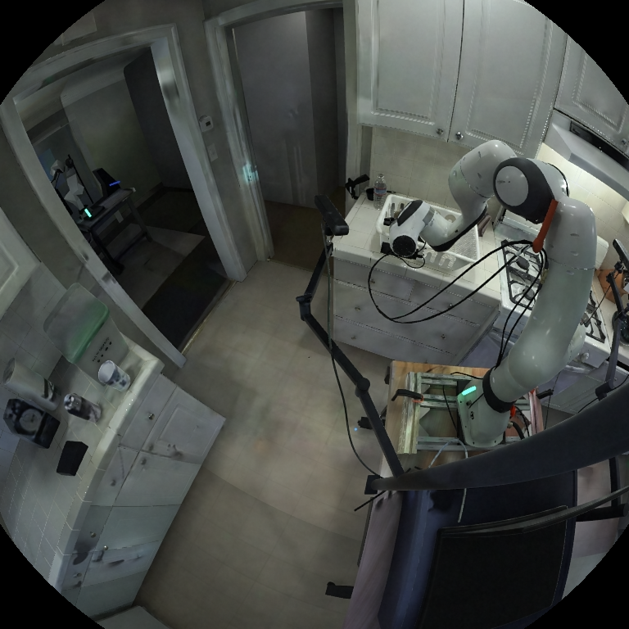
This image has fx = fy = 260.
**How far into the scene is the counter drawer at (385, 347), counting from the camera (feet)? Use a full sentence.**
The counter drawer at (385, 347) sits 5.1 ft from the camera.

**Between the counter drawer at (385, 347) and the lidded container at (77, 321), what's the distance (feet)? Use a full sentence.**
In the real scene, the counter drawer at (385, 347) and the lidded container at (77, 321) are separated by 5.1 ft, point to point.

**distance from the surface at (201, 415) to the cabinet door at (421, 63) (feet)? Use a full sentence.**
The distance separating the surface at (201, 415) and the cabinet door at (421, 63) is roughly 6.0 ft.

**What distance is there between the surface at (141, 319) and the surface at (367, 331) (feet)? Use a full sentence.**
The direct distance between the surface at (141, 319) and the surface at (367, 331) works out to 4.5 ft.

**Distance from camera to the cabinet door at (421, 63): does it exceed 4.4 ft? True or false?**
False

**How far does the surface at (141, 319) lie from the point of view of this shot (feet)? Use a full sentence.**
The z-distance from the camera to the surface at (141, 319) is 4.3 ft.

**Figure out whether the surface at (228, 336) or the surface at (319, 144) is nearer the camera. Use a full sentence.**
Looking at the surface at (319, 144) and the surface at (228, 336), what sits nearer the lens is the surface at (228, 336).

**distance from camera to the lidded container at (77, 321) (feet)? Use a full sentence.**
Judging by eye, the lidded container at (77, 321) is 2.1 ft from the camera.

